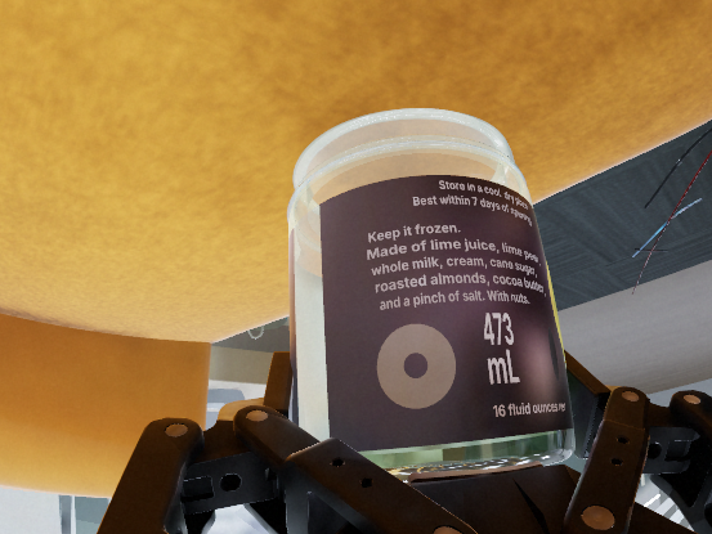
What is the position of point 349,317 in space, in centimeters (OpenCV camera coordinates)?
(-0.2, 1.2, 11.9)

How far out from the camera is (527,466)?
0.093 m

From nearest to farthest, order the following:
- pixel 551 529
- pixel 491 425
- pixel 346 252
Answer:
pixel 551 529 < pixel 491 425 < pixel 346 252

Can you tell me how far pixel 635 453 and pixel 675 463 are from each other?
0.042 metres

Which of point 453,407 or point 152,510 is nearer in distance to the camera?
point 152,510

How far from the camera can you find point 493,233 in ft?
0.405

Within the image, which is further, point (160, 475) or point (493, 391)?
point (493, 391)

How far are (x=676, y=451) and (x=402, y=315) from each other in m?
0.087

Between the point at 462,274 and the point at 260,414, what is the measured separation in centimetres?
5.8

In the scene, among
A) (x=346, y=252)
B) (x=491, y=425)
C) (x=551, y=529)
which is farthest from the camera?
(x=346, y=252)

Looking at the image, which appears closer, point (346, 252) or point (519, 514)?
point (519, 514)

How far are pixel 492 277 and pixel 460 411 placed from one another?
1.34 inches

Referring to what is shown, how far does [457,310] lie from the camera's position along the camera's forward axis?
11.3 cm

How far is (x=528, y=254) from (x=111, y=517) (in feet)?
0.382

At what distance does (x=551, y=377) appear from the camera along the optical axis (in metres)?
0.116

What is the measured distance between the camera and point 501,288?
0.385ft

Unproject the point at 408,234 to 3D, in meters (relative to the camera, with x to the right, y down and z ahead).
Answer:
(0.013, -0.008, 0.121)

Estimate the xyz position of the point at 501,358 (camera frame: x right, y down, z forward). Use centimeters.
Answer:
(3.4, 2.1, 11.0)

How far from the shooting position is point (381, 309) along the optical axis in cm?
11.6

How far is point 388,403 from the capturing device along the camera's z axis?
0.107 meters

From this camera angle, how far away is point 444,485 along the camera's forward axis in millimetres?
87

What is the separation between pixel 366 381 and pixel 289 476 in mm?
32

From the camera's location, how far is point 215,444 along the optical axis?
0.105 meters
